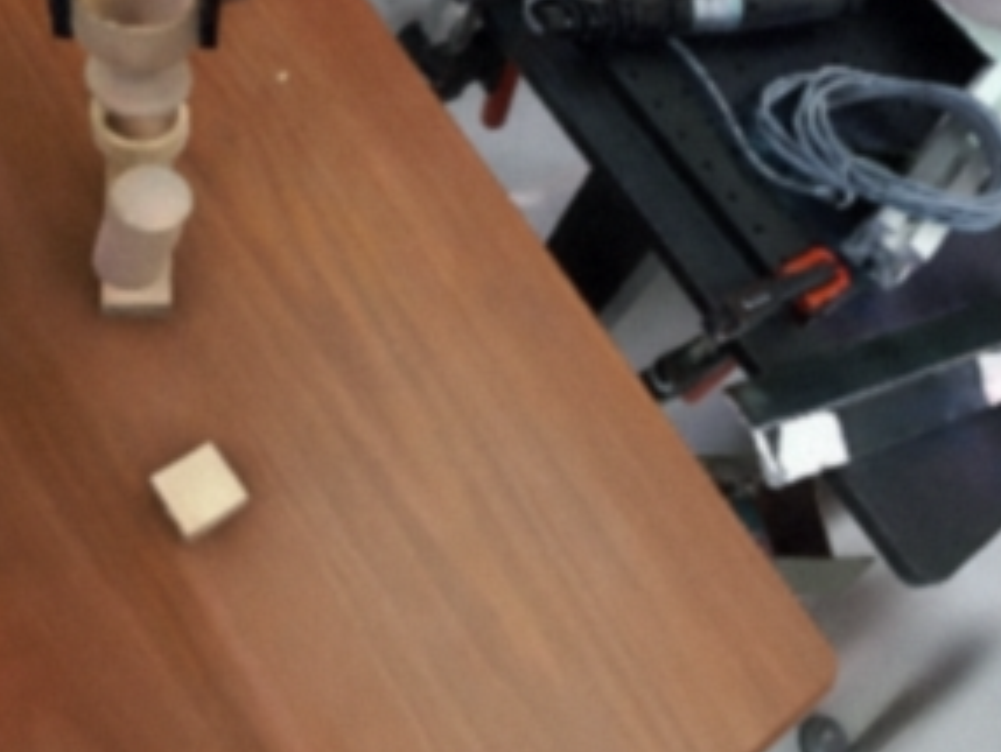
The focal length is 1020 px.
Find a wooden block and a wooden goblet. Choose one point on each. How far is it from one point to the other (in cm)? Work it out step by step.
Wooden block: at (194, 487), depth ≈ 42.1 cm
Wooden goblet: at (110, 1), depth ≈ 39.3 cm
Difference across the image ≈ 19.5 cm
Depth difference = 42.1 − 39.3 = 2.8 cm
Distance = √(difference across the image² + depth difference²) = √(19.5² + 2.8²) = 19.7 cm
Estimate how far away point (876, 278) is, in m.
0.62
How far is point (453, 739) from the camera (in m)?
0.42
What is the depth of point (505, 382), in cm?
50.1
